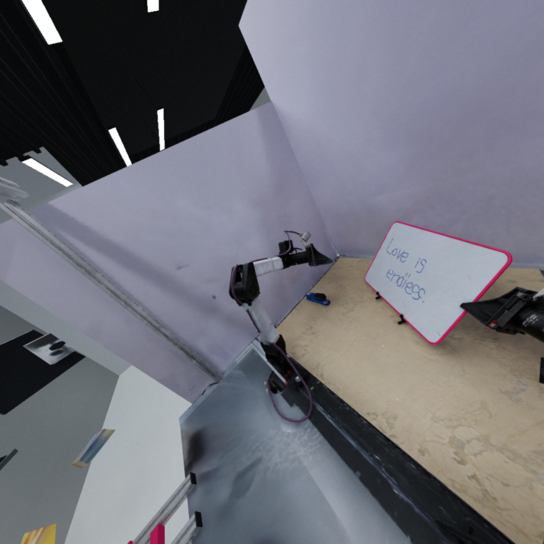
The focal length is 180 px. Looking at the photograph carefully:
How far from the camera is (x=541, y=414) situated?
0.369 metres

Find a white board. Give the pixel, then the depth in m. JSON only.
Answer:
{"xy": [399, 270], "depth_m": 0.692}

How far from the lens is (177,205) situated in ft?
2.349

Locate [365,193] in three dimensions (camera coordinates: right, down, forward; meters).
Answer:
(0.444, -0.373, 0.847)

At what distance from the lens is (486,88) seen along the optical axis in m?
0.455

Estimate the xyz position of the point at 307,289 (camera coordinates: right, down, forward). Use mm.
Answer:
(228, 115, 1147)

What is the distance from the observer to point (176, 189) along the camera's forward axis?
708 mm

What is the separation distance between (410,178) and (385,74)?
1.117 feet

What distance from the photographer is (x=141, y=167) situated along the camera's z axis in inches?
25.34

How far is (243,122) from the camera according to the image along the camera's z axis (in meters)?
0.813

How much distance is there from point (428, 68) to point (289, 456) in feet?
3.834

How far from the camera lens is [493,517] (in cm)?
31.6

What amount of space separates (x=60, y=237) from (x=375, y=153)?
3.784 feet

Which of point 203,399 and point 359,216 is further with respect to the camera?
point 359,216

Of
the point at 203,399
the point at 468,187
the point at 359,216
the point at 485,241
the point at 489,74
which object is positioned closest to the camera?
the point at 489,74

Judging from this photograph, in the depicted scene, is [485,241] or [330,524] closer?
[330,524]

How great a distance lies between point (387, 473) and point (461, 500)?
12.4cm

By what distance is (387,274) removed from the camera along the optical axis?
2.452 feet
